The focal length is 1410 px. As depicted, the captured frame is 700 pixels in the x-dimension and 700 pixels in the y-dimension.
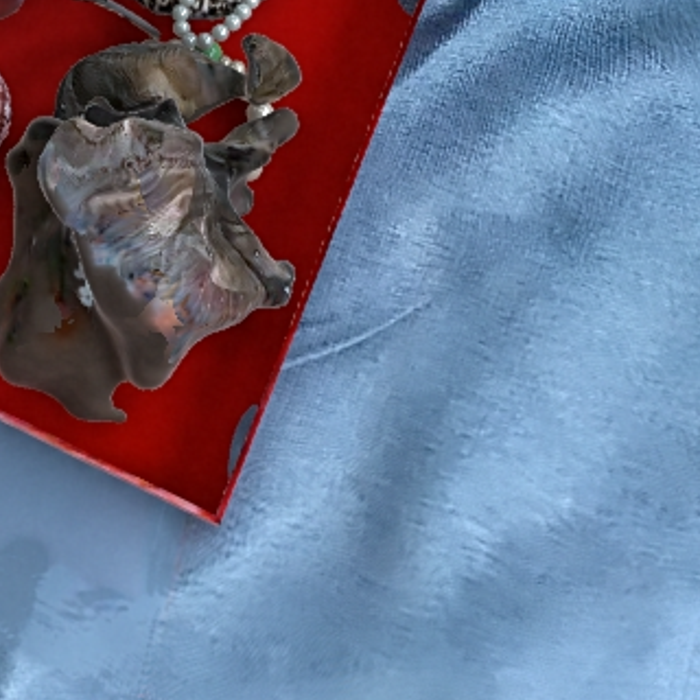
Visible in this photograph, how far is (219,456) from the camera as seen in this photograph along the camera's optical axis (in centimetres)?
45.9

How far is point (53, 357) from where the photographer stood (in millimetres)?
427

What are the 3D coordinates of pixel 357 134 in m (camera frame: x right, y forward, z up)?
(0.003, 0.480, 0.074)

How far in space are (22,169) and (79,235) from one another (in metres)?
0.035

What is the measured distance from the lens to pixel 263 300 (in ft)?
1.374

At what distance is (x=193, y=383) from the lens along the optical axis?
462 mm

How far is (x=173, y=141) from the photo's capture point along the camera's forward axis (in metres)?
0.392

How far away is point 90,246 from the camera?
39.5 centimetres

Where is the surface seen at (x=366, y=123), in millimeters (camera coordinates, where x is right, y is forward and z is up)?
(6, 481, 77)

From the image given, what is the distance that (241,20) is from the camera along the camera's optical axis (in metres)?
0.481

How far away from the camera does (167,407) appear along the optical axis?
0.460 metres
